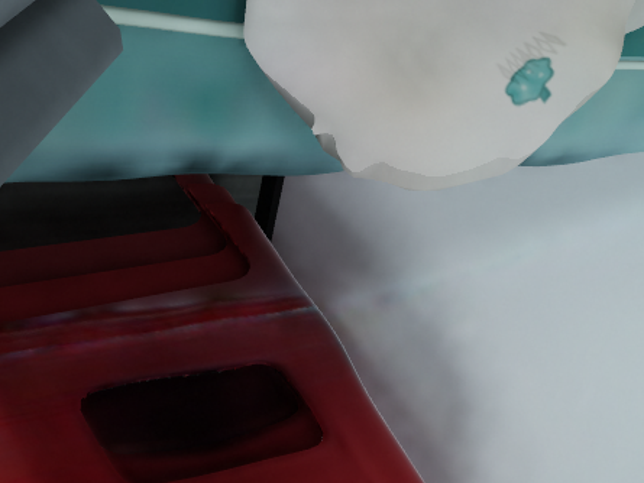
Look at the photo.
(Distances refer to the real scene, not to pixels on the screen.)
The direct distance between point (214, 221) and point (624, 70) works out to 62.8 centimetres.
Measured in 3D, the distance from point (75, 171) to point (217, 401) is 50.1 centimetres.
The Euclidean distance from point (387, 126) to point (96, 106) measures 6.6 centimetres.
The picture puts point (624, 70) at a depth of 29.6 centimetres.
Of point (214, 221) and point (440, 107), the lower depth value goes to point (440, 107).
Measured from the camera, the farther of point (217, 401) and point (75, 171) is point (217, 401).
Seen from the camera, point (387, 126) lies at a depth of 20.5 centimetres.
